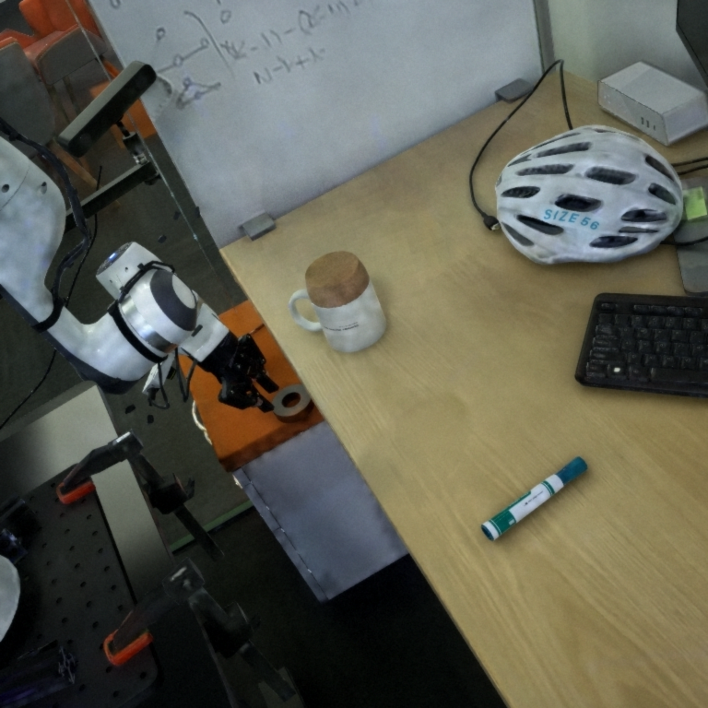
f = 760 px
Q: How far do you reckon the yellow-green sticky note @ x=696, y=194 is from the white box @ x=655, y=107?
A: 18.3 centimeters
Q: Is the white bike helmet @ x=626, y=203 nearer the camera than the black cable @ x=493, y=224, or is it the reverse?
A: The white bike helmet
Q: Give me the depth of the white cup @ x=337, y=300.
A: 98.6 centimeters
